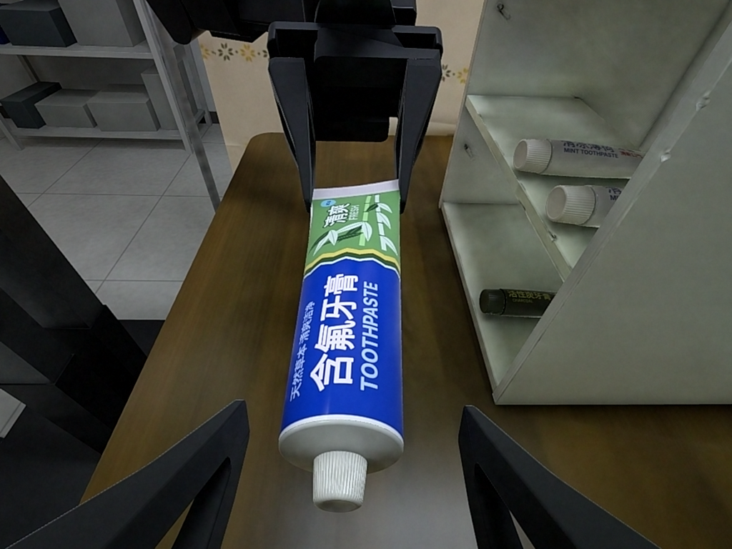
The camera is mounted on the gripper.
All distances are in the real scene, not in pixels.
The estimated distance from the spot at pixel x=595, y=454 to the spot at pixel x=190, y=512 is 34.2 centimeters.
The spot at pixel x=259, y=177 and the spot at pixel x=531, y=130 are 42.3 centimeters apart.
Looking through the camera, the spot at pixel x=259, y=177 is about 59.6 centimeters away.
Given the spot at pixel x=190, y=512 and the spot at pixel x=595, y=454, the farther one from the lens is the spot at pixel x=595, y=454.
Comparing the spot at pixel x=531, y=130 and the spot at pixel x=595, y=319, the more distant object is the spot at pixel x=531, y=130.
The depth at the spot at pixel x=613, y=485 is 28.8 centimeters.
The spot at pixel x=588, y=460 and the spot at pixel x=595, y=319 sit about 14.8 centimeters from each other.
